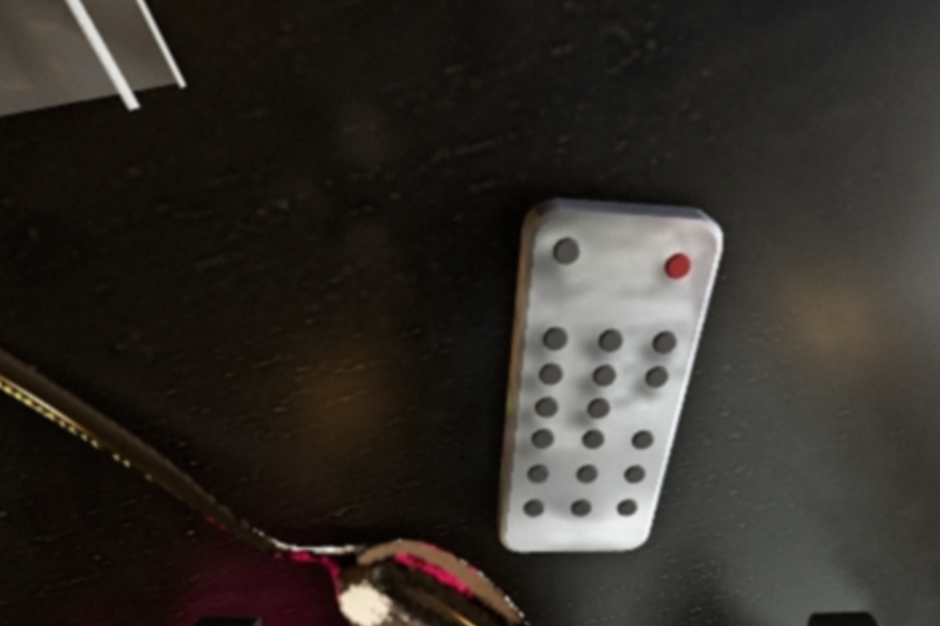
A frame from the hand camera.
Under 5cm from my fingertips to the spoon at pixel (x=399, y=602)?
no

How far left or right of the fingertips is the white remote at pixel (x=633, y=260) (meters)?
0.021m to the right

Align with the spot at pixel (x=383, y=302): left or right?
left

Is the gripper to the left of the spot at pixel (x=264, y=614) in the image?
no

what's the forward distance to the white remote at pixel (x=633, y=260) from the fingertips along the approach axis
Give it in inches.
2.4in

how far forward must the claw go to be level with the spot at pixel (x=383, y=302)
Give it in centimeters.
6.6cm

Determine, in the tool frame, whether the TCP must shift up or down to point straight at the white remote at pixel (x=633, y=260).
up

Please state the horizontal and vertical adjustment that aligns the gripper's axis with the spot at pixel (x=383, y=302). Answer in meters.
0.035m to the left / 0.025m up

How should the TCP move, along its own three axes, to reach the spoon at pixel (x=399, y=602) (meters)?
0.042m to the left / 0.074m down / 0.075m forward

